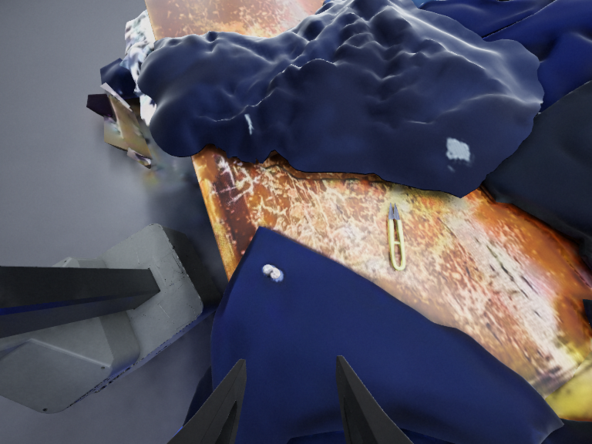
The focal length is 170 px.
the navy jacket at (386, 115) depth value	25.9 cm
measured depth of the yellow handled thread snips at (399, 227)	26.8 cm
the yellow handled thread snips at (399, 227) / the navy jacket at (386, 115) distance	17.1 cm
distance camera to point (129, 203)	111.5 cm
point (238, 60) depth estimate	30.2 cm
